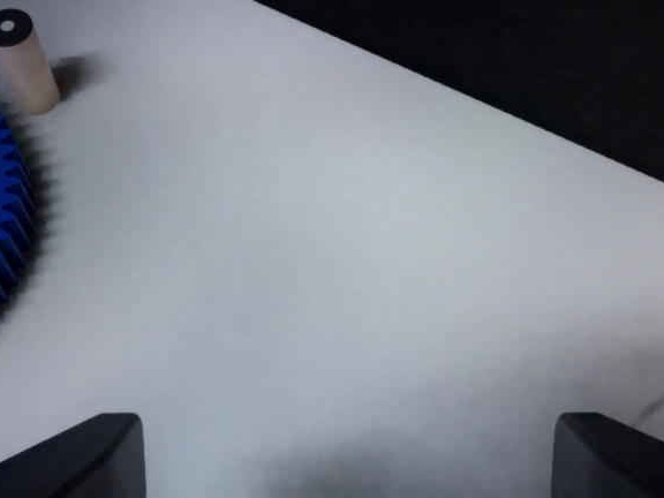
dist the point at (x=461, y=491) to the point at (x=246, y=219) (millimeters) ... 55
the point at (x=397, y=82) z-depth (millimeters) ... 174
camera-to-point at (x=263, y=229) distance (millimeters) ... 159
camera-to-point at (x=570, y=84) distance (millimeters) ... 182
depth of the point at (x=354, y=21) (millimeters) ... 189
d(the point at (x=481, y=118), the point at (x=397, y=82)) (millimeters) ... 16
